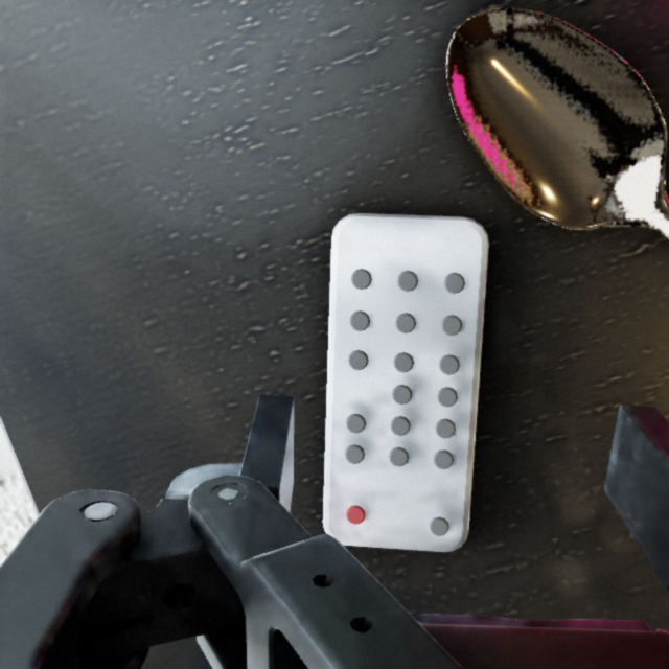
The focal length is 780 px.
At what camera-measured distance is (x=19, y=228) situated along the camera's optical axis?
237 millimetres

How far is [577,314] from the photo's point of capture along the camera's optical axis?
0.23 m

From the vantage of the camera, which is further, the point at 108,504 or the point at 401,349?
the point at 401,349

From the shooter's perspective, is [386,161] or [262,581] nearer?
[262,581]

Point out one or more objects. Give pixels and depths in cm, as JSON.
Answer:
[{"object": "spoon", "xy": [570, 151], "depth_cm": 21.7}, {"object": "white remote", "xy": [378, 342], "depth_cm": 22.4}]

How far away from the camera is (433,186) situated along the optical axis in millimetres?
224

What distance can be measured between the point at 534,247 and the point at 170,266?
0.11m

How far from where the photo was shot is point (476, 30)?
0.20 metres

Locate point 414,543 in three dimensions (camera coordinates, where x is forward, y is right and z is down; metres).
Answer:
(0.235, 0.024, 0.063)

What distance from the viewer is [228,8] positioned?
0.22m

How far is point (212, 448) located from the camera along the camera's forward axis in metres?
0.25

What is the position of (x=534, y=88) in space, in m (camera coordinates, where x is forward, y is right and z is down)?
(0.211, 0.054, -0.066)

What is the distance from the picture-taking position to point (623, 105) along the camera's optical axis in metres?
0.21

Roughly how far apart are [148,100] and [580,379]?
150 millimetres

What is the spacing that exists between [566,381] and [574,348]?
10mm

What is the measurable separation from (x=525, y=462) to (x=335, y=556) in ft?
0.49

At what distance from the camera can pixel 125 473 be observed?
25.0 centimetres

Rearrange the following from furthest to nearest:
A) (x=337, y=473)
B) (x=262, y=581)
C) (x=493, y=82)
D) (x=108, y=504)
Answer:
(x=337, y=473) > (x=493, y=82) > (x=108, y=504) > (x=262, y=581)
